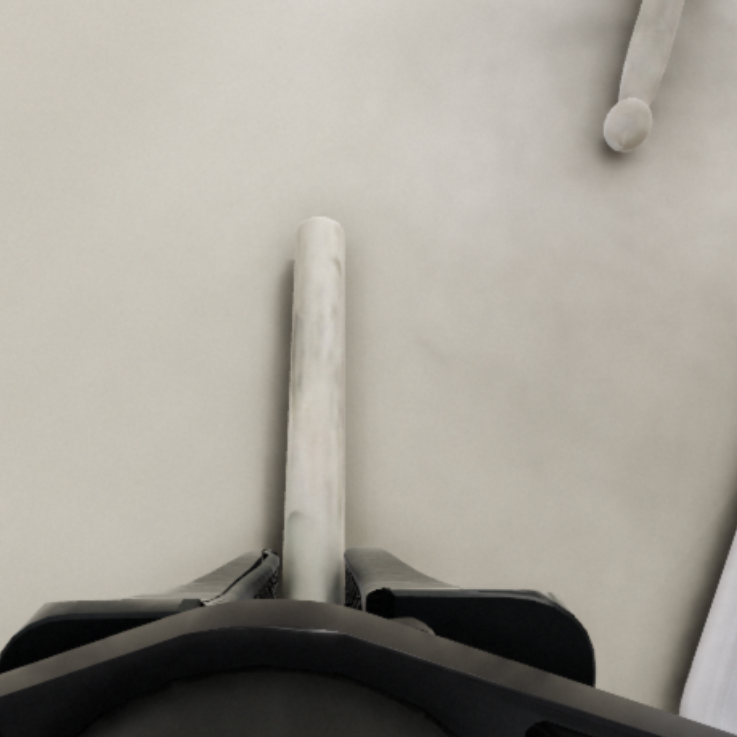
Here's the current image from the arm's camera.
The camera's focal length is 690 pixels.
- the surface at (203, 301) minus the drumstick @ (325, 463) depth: 3.6 cm
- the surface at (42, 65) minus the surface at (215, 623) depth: 17.2 cm
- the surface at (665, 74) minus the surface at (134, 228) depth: 4.2 cm
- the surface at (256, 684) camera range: 6.5 cm
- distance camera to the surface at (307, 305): 18.5 cm
